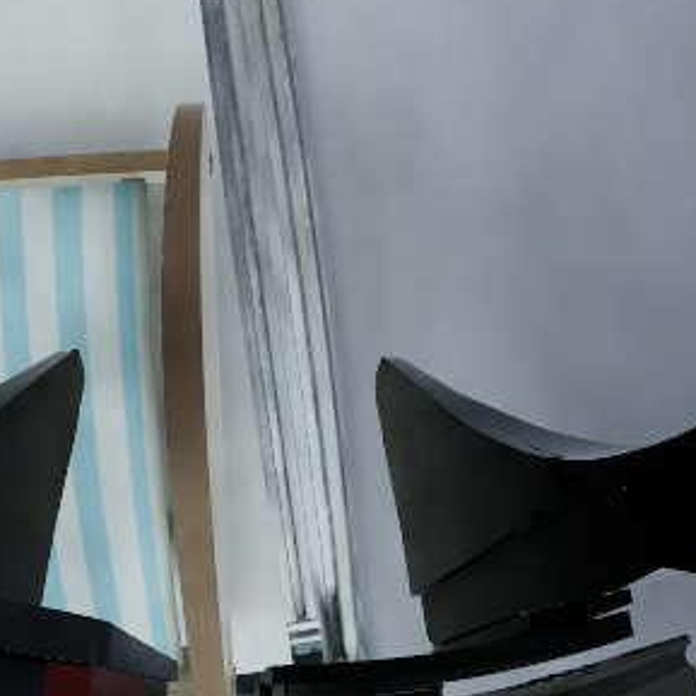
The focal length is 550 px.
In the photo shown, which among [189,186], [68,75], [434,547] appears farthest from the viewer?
[68,75]

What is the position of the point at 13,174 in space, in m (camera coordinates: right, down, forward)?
(-0.178, -0.090, 0.244)

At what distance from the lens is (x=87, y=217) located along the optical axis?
0.280 m

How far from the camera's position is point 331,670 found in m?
0.070

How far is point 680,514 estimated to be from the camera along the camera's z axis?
49 mm

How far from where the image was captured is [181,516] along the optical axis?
0.155 meters

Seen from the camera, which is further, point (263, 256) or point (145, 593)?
point (263, 256)

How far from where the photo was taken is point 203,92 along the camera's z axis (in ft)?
1.223

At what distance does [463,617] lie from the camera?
102mm

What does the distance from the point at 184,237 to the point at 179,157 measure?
3.4cm

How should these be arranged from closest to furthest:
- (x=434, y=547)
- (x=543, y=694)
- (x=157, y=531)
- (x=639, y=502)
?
(x=543, y=694)
(x=639, y=502)
(x=434, y=547)
(x=157, y=531)

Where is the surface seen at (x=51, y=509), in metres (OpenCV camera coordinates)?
(-0.070, 0.042, 0.116)

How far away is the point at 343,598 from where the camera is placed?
0.505 metres

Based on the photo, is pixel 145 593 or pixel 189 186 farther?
pixel 145 593

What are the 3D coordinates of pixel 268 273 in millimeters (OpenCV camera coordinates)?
(-61, -57, 418)

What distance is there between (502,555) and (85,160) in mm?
267

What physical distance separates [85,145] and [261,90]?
153mm

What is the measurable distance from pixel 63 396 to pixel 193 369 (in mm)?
38

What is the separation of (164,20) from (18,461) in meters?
0.388

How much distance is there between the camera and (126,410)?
0.987 feet

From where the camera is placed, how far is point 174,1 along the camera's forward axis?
354mm

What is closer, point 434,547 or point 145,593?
point 434,547

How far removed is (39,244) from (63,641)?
310mm
